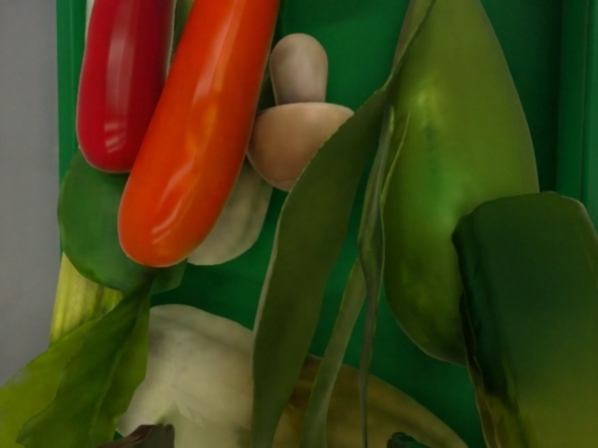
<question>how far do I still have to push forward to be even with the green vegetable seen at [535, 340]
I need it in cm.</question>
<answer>About 1.1 centimeters along the axis.</answer>
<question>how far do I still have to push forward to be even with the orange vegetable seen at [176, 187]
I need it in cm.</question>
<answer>About 8.0 centimeters along the axis.</answer>
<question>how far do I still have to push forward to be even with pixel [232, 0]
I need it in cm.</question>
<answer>About 11.3 centimeters along the axis.</answer>
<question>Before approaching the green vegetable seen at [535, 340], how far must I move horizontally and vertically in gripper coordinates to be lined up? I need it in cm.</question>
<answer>Move 6.4 centimeters to the right and 1.5 centimeters up.</answer>
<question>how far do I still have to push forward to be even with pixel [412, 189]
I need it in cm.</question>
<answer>About 6.4 centimeters along the axis.</answer>
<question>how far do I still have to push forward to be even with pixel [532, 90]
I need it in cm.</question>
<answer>About 13.5 centimeters along the axis.</answer>
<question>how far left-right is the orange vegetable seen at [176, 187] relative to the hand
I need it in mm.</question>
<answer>39 millimeters to the left.</answer>
